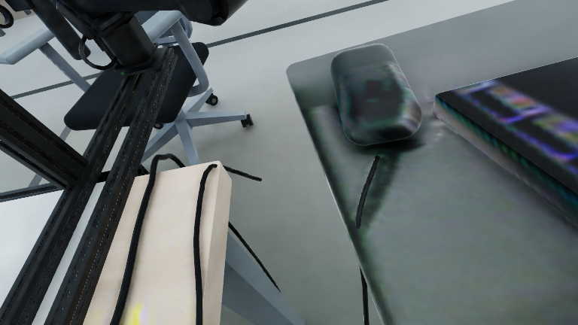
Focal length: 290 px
(1) What's the minimum gripper opening that fits around the mouse located at x=364, y=98?
Solution: The span of the mouse located at x=364, y=98 from edge to edge is 2.3 inches.
